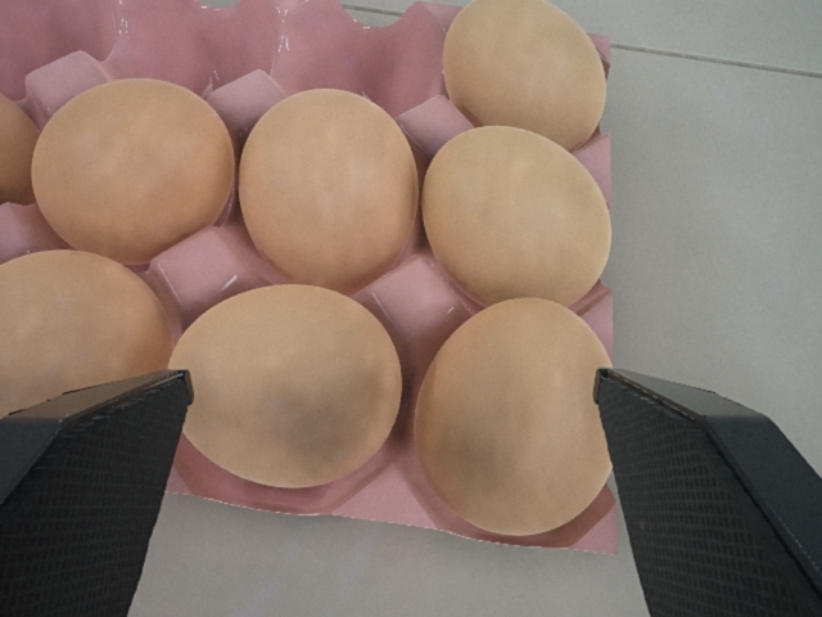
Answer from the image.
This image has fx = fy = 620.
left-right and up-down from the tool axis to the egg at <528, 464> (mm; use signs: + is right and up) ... [+24, -22]
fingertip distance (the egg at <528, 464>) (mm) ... 33
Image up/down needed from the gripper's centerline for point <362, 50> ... up
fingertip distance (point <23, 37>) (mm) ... 184
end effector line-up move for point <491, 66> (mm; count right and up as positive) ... [+22, +36]
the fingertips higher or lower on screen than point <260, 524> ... higher
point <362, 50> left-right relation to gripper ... left
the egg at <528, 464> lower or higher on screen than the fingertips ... lower
